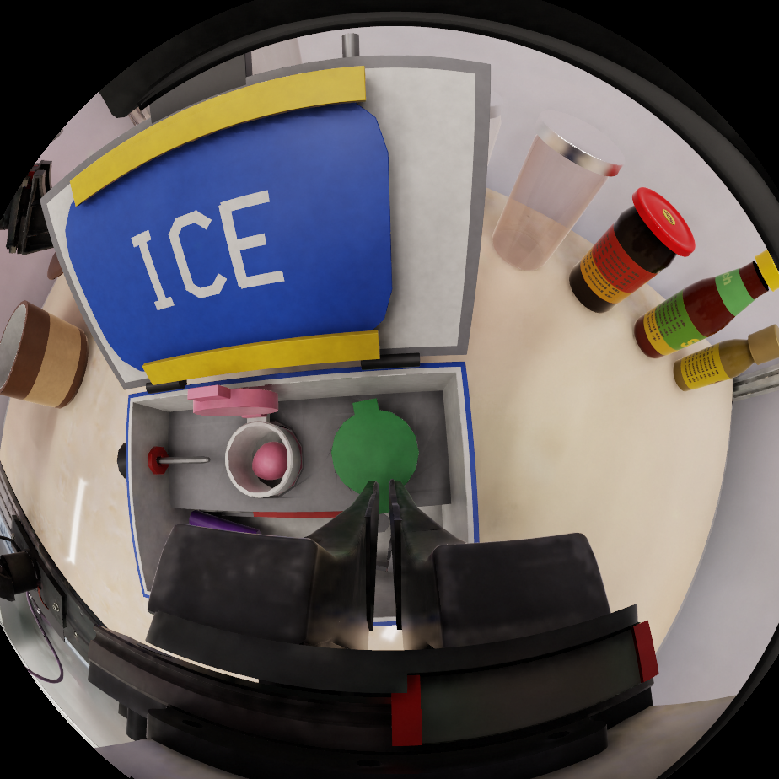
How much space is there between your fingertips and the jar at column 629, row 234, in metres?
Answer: About 0.256 meters
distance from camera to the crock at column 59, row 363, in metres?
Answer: About 0.194 meters
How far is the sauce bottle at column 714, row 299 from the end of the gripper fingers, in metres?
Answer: About 0.302 meters
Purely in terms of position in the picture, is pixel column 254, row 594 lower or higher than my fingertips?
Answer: Lower
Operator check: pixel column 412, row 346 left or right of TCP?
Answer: Right
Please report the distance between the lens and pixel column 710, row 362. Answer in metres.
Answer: About 0.197 meters
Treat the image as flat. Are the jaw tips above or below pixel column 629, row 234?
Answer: Below
